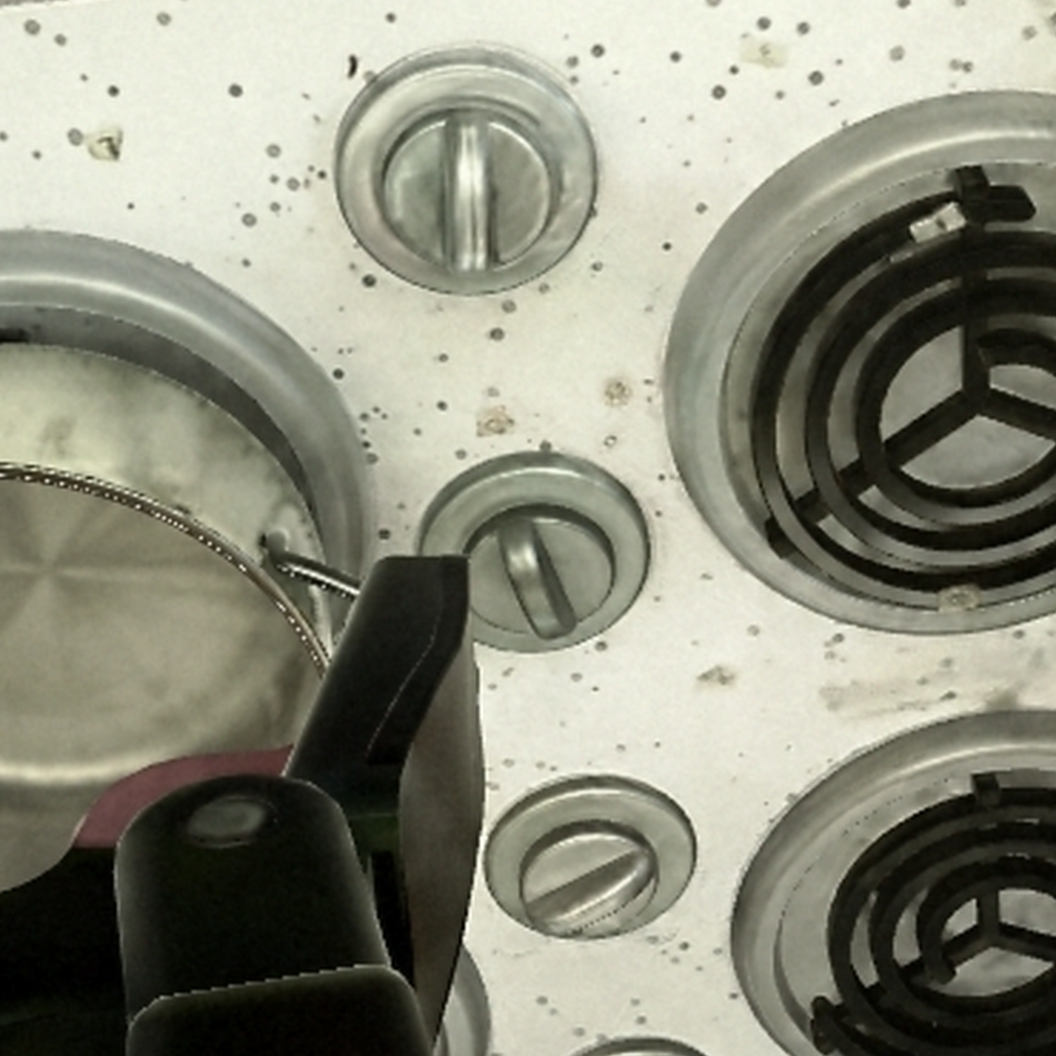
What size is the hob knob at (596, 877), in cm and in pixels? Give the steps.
True span ≈ 3.5 cm
Endpoints: (517, 877), (659, 877)
Apparent span = 659 - 517 = 142 px
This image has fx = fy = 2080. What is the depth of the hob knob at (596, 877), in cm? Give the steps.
Depth = focal length × true span / apparent span = 2080 × 3.5 / 142 = 51.3 cm
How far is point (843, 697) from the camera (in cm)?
51.1
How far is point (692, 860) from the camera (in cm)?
52.9
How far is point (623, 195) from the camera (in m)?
0.43
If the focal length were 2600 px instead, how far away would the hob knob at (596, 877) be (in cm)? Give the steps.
Depth = focal length × true span / apparent span = 2600 × 3.5 / 142 = 64.1 cm
